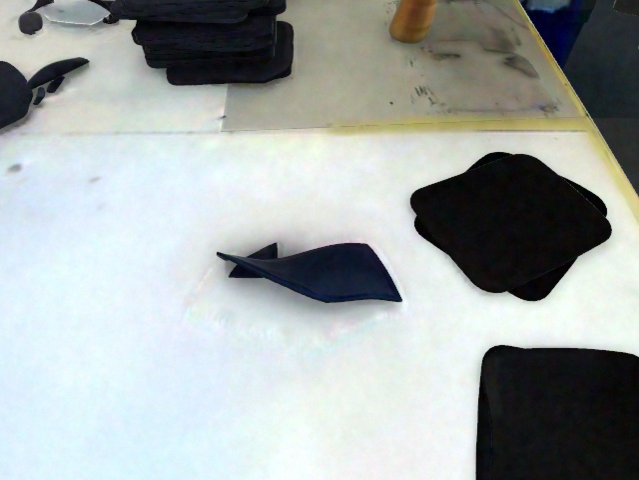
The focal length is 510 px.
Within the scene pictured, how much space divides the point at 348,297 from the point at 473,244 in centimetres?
10.8

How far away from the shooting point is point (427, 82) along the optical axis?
521 mm

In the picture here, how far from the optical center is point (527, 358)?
31.6 centimetres

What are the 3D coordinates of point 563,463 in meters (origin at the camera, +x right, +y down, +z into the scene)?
(0.135, 0.123, 0.276)

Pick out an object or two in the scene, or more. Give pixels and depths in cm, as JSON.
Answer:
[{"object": "dark fabric scrap", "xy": [337, 283], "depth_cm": 34.7}]

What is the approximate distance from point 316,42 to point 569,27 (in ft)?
3.95

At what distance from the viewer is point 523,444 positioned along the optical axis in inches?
11.13

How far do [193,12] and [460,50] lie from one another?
286 mm

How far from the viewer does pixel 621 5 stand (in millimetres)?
362

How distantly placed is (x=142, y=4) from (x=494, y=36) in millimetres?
380

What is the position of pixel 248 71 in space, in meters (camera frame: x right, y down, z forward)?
(-0.071, -0.169, 0.517)

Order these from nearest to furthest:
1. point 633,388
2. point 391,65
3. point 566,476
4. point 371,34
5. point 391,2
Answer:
point 566,476 < point 633,388 < point 391,65 < point 371,34 < point 391,2

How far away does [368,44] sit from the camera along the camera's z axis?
1.869 feet

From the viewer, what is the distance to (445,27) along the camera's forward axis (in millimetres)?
594

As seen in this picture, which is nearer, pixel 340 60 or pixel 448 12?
pixel 340 60

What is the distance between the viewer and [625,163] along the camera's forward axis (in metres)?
1.01

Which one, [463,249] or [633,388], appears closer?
[633,388]

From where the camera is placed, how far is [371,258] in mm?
373
